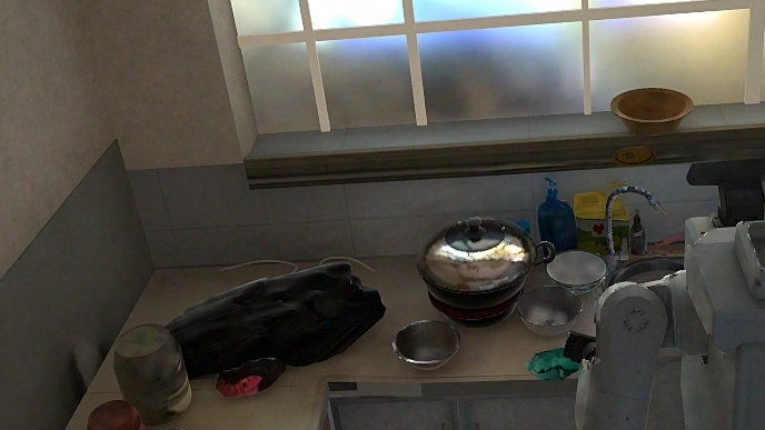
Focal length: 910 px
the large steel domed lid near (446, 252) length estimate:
1.1 feet
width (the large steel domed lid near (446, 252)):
0.7 feet
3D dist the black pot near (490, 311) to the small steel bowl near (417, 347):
0.8 feet
